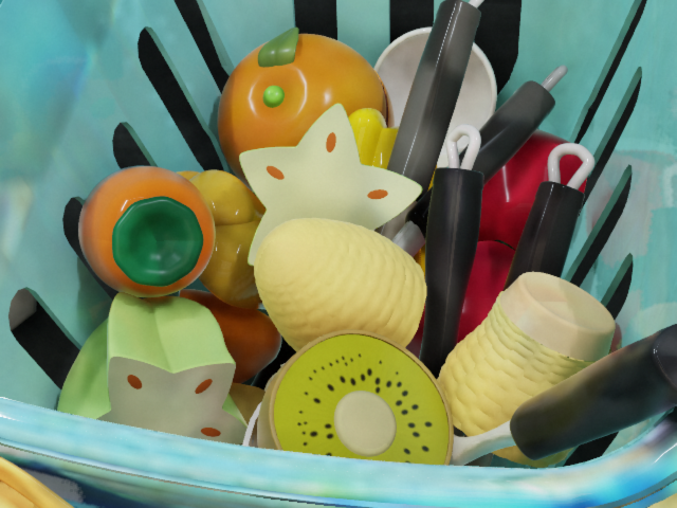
the orange toy food located at (150,252) or point (491,123) nearer to camera
The orange toy food located at (150,252).
How much distance separates the camera from point (367,97)?
35.6cm.
Find the depth of the kitchen utensil located at (457,205).
29.8cm.
Check whether the distance from the camera to point (405,223) exceeds 20cm. Answer yes or no.
Yes.
